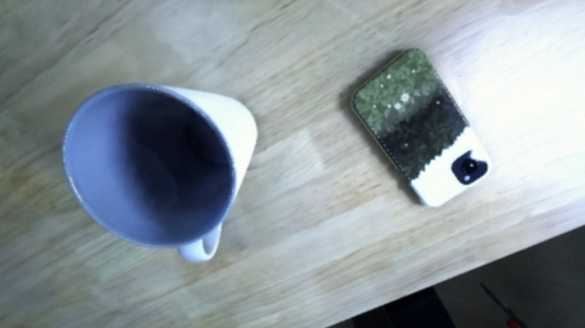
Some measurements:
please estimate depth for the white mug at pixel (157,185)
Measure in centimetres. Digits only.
17
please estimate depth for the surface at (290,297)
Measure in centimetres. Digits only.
30
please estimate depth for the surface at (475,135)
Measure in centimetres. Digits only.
23
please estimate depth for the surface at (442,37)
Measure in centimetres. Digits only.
22
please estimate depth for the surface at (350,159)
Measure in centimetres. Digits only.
25
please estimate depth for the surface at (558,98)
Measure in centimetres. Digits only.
23
